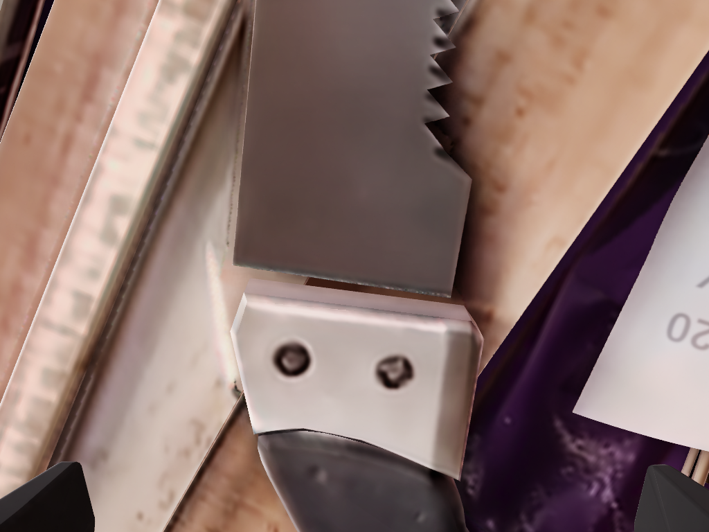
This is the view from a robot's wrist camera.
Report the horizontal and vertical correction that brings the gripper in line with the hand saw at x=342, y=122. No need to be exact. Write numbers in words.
One centimetre to the left; four centimetres up
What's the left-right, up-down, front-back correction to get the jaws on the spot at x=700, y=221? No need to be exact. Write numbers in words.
Nine centimetres to the right; one centimetre up; ten centimetres forward
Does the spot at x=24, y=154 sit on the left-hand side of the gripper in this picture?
Yes
